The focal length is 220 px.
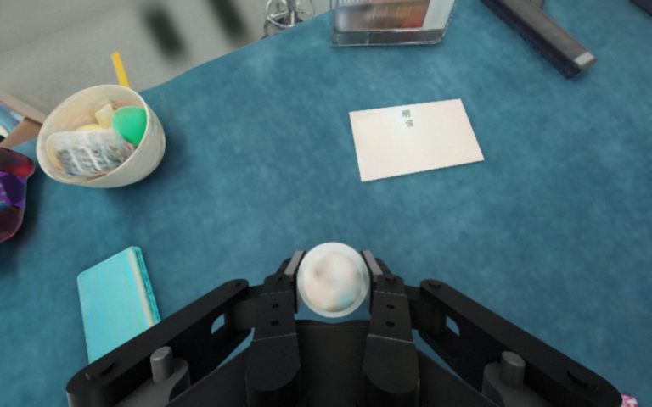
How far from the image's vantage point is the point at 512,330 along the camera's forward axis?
7.1 cm

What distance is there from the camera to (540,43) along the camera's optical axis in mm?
288

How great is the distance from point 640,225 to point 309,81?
0.401 m

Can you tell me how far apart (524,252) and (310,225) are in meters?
0.224

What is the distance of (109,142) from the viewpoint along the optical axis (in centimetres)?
23.0

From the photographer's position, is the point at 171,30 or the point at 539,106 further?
the point at 171,30

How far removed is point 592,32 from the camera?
0.301 m

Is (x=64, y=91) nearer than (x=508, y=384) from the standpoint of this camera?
No

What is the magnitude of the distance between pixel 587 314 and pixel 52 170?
541 millimetres

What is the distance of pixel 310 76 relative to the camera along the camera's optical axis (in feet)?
0.987

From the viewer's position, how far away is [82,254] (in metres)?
0.249

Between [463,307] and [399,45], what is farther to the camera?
[399,45]

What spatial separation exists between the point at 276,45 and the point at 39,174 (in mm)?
345

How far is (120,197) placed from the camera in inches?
10.45

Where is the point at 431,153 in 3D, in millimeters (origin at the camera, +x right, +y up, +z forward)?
(123, 58, 261)

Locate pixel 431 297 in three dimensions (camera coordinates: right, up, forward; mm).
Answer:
(44, -39, 93)

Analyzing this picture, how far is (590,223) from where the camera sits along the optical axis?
0.771ft

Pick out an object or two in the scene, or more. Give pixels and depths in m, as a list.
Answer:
- white paper card (429, 136): 0.267 m
- folding laptop stand (571, 54): 0.273 m
- cream bowl (85, 102): 0.249 m
